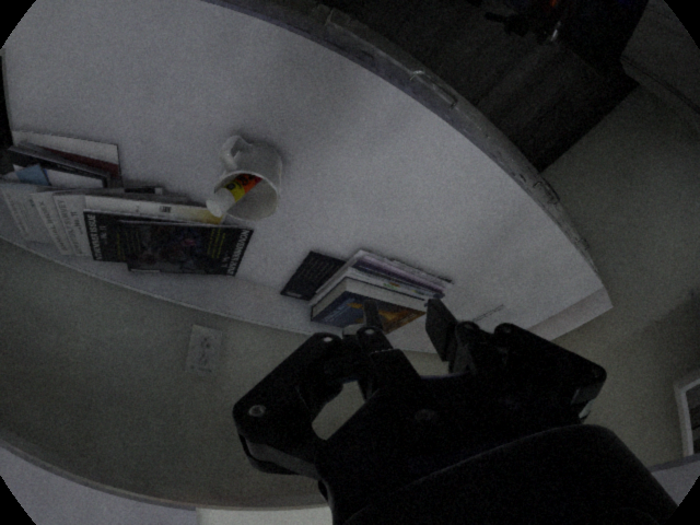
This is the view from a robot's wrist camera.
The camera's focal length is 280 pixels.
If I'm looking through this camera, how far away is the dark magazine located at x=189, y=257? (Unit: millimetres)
551 millimetres
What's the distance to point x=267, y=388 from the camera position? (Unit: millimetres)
81 millimetres
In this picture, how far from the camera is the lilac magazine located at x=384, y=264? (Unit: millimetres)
622 millimetres
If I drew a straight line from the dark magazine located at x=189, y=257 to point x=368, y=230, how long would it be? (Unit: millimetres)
392 millimetres
